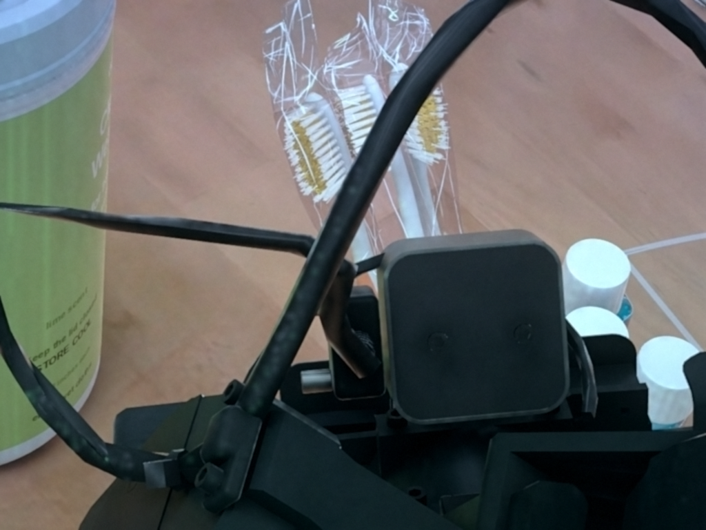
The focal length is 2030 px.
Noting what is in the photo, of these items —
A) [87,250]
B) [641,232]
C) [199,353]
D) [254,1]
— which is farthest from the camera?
[254,1]

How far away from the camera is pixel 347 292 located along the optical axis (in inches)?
16.61

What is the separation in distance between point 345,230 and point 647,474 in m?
0.08

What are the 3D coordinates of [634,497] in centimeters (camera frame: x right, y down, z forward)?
(5.7, 4.7, 40.7)

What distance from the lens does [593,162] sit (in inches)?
33.19

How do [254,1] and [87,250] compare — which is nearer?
[87,250]

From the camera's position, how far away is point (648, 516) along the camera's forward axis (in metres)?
0.40

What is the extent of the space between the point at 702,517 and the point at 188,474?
0.10 m

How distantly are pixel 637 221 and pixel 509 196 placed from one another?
53 millimetres

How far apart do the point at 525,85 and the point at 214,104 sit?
0.14m

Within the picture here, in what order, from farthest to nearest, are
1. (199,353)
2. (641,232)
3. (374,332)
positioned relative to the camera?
(641,232)
(199,353)
(374,332)

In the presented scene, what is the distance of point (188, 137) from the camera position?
2.706 feet

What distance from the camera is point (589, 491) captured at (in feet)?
1.40

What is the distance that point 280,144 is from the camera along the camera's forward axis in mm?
828

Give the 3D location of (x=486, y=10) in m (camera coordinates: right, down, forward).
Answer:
(0.025, -0.048, 0.379)

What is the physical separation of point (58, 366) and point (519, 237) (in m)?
0.25

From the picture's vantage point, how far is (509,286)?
47.3 cm

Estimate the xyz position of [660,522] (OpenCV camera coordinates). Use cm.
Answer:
(5.9, 4.9, 39.0)

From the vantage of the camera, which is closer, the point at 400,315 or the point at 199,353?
the point at 400,315

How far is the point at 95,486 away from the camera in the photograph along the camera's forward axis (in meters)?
0.71

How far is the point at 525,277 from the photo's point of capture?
473 mm

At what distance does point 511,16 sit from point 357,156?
1.760 feet

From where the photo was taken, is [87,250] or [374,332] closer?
[374,332]
